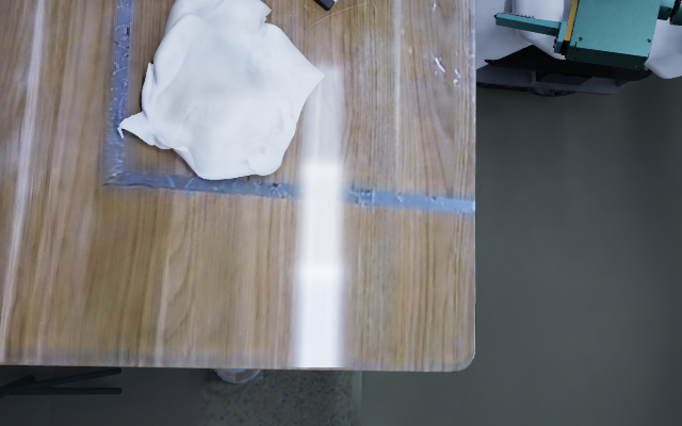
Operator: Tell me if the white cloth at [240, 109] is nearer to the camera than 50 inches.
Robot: Yes
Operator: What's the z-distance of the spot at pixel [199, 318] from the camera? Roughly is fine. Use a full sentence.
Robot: The picture puts the spot at pixel [199, 318] at a depth of 28 inches.
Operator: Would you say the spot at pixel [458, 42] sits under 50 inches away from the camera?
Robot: Yes
